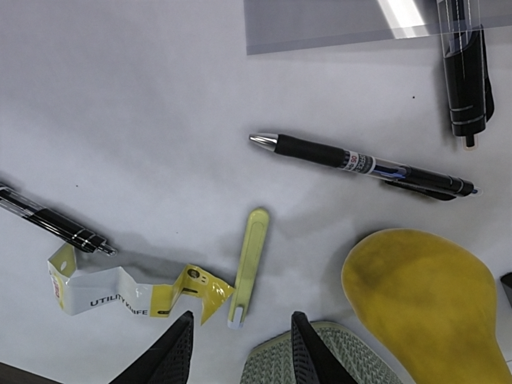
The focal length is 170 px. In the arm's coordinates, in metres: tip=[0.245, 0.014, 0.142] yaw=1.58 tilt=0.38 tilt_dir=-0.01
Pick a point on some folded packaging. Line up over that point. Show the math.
Folded packaging: pixel (93, 284)
Going straight down, the gripper lands at: (247, 257)
Offset right in the picture ≈ -0.104 m
Offset up in the picture ≈ -0.007 m
Picture right, in the arm's axes = (cos(yaw), sin(yaw)) = (cos(1.58), sin(1.58)) = (-0.009, 1.000)
Picture up, in the arm's axes = (-sin(yaw), cos(yaw)) = (-1.000, -0.009)
Move = offset right · picture right + offset up · picture up = -0.104 · (-0.009, 1.000) + (-0.007) · (-1.000, -0.009) = (0.008, -0.104) m
New position = tip + move = (0.245, 0.014) + (0.008, -0.104) = (0.253, -0.090) m
Length of the move = √(0.008² + (-0.104)²) = 0.104 m
Lined up before the move (within 0.02 m)? 0.104 ≥ 0.02, so no
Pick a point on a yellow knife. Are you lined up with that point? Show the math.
Yellow knife: pixel (257, 222)
Going straight down, the gripper lands at: (247, 257)
Offset right in the picture ≈ 0.007 m
Offset up in the picture ≈ 0.031 m
Picture right, in the arm's axes = (cos(yaw), sin(yaw)) = (cos(1.58), sin(1.58)) = (-0.009, 1.000)
Picture up, in the arm's axes = (-sin(yaw), cos(yaw)) = (-1.000, -0.009)
Move = offset right · picture right + offset up · picture up = 0.007 · (-0.009, 1.000) + 0.031 · (-1.000, -0.009) = (-0.031, 0.007) m
New position = tip + move = (0.245, 0.014) + (-0.031, 0.007) = (0.214, 0.021) m
Length of the move = √((-0.031)² + 0.007²) = 0.032 m
Lined up (within 0.02 m)? 0.032 ≥ 0.02, so no
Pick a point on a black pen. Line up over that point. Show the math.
Black pen: pixel (461, 187)
Going straight down, the gripper lands at: (247, 257)
Offset right in the picture ≈ 0.129 m
Offset up in the picture ≈ 0.058 m
Picture right, in the arm's axes = (cos(yaw), sin(yaw)) = (cos(1.58), sin(1.58)) = (-0.009, 1.000)
Picture up, in the arm's axes = (-sin(yaw), cos(yaw)) = (-1.000, -0.009)
Move = offset right · picture right + offset up · picture up = 0.129 · (-0.009, 1.000) + 0.058 · (-1.000, -0.009) = (-0.059, 0.128) m
New position = tip + move = (0.245, 0.014) + (-0.059, 0.128) = (0.186, 0.142) m
Length of the move = √((-0.059)² + 0.128²) = 0.141 m
Lined up before the move (within 0.02 m)? 0.141 ≥ 0.02, so no
